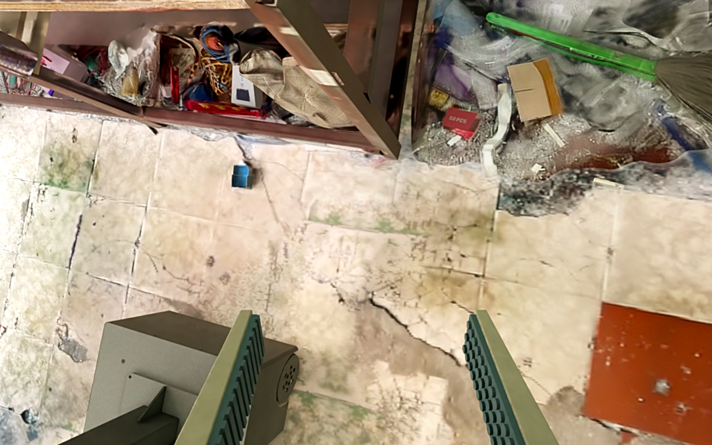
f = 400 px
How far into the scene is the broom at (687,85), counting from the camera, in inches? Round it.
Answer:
~38 inches
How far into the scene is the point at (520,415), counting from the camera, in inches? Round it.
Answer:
~4 inches
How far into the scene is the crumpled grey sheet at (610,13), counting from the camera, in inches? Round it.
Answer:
~41 inches
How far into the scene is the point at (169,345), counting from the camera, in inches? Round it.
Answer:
~41 inches
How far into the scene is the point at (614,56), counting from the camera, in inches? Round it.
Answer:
~40 inches
